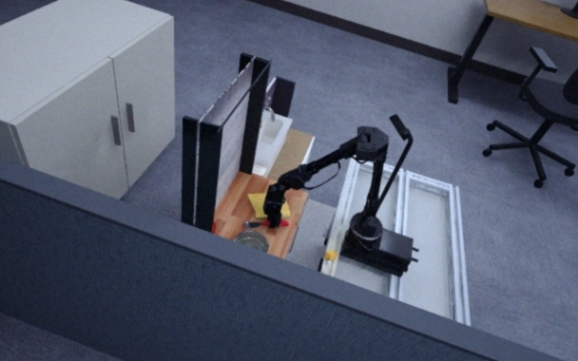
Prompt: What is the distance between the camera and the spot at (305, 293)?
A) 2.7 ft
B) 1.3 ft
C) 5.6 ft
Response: A) 2.7 ft

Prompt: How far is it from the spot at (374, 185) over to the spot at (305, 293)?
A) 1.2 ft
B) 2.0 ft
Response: A) 1.2 ft

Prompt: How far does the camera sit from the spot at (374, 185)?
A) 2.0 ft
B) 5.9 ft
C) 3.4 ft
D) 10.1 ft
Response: C) 3.4 ft

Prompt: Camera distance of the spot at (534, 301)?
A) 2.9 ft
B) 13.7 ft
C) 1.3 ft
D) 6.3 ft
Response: D) 6.3 ft

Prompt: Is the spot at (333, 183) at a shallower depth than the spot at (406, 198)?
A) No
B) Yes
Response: A) No

